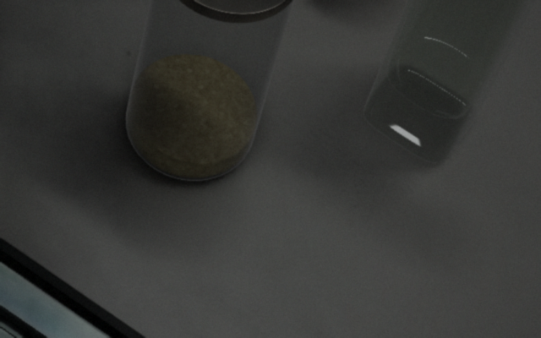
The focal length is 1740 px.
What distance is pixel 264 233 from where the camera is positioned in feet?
3.03

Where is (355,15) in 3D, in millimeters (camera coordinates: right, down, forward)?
(49, -89, 1008)

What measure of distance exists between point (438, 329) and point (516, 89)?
166 millimetres

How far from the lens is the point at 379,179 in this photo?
3.129ft

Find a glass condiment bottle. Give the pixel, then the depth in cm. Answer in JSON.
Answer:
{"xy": [462, 44], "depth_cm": 87.1}

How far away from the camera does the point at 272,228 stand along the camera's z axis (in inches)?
36.47

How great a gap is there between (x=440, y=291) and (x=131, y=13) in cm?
23.5

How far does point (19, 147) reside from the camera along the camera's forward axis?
36.41 inches

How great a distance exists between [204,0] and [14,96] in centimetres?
18.1

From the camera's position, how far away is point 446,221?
3.108ft

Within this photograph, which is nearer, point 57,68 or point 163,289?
point 163,289

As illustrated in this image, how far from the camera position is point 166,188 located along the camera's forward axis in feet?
3.04

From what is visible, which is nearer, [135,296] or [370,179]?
[135,296]

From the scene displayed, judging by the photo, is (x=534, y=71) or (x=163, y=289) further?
(x=534, y=71)

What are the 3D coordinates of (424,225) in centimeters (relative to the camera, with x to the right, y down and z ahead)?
(8.4, 3.0, 94.4)

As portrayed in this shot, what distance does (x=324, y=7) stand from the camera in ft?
3.31

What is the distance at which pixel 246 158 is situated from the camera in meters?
0.95

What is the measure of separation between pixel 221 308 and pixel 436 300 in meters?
0.12
